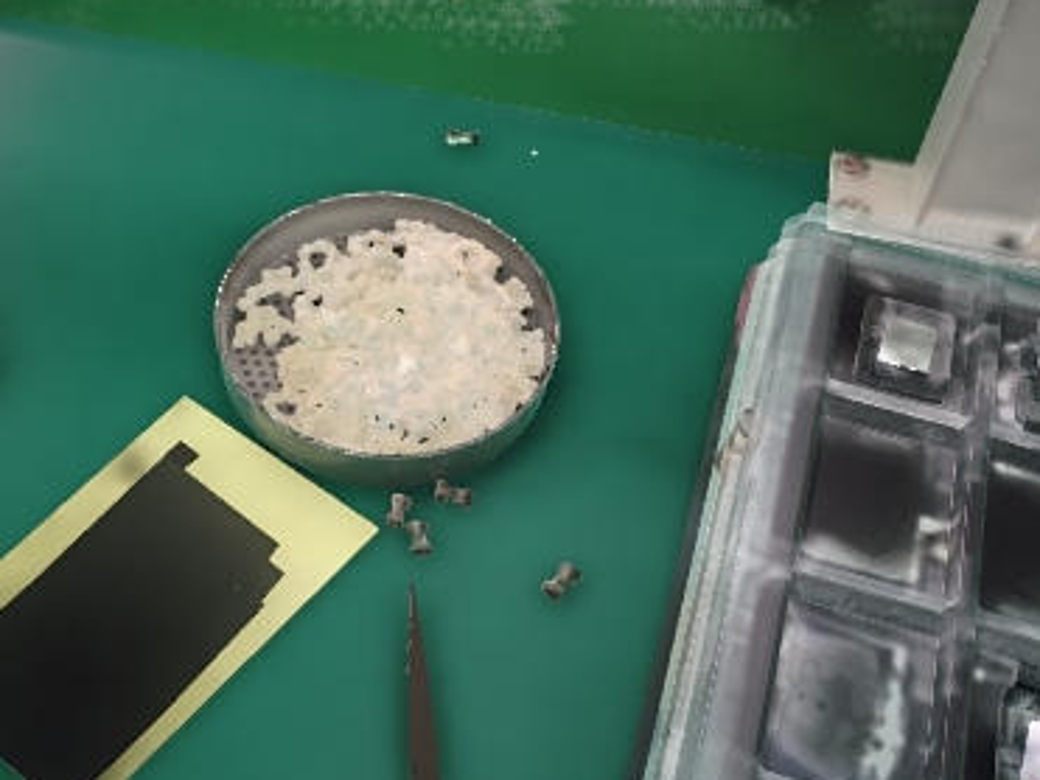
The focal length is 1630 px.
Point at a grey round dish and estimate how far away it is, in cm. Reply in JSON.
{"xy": [250, 368], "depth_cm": 55.5}
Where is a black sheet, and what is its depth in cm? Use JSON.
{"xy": [211, 582], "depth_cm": 50.1}
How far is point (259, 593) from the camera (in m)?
0.500
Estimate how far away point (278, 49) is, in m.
0.666
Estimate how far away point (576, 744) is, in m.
0.475
